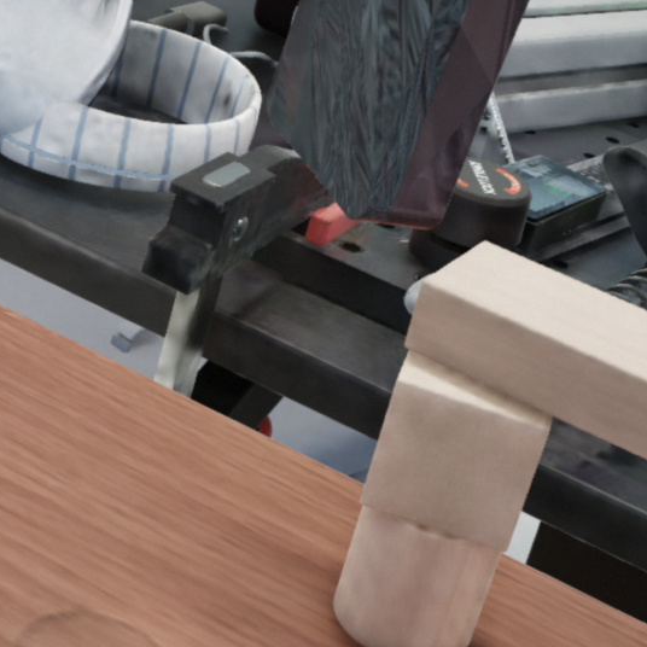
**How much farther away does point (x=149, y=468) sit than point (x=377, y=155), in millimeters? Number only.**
262

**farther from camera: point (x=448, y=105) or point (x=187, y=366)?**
point (x=187, y=366)

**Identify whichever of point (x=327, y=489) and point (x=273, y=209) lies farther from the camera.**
point (x=273, y=209)

